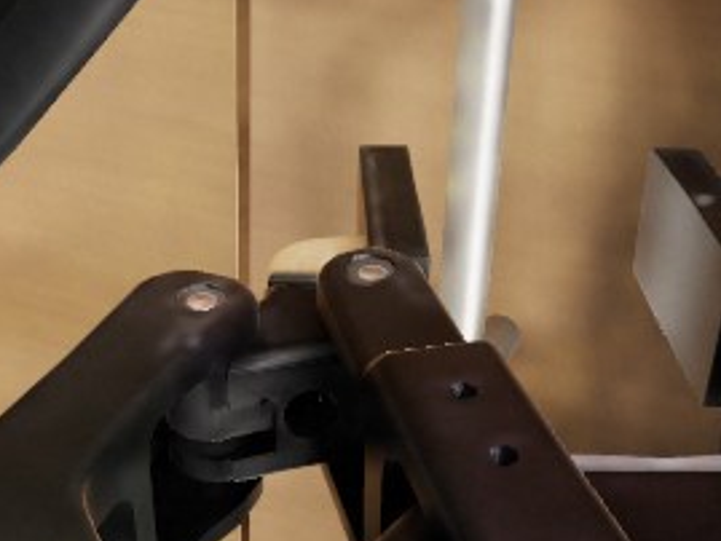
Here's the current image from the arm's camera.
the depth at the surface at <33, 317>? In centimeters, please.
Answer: 31.8
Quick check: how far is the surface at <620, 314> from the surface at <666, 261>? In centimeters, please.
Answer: 8.3
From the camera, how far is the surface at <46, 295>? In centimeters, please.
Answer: 31.2
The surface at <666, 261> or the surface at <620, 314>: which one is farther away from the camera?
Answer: surface at <620, 314>
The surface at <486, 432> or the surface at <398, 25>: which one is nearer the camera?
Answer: surface at <486, 432>
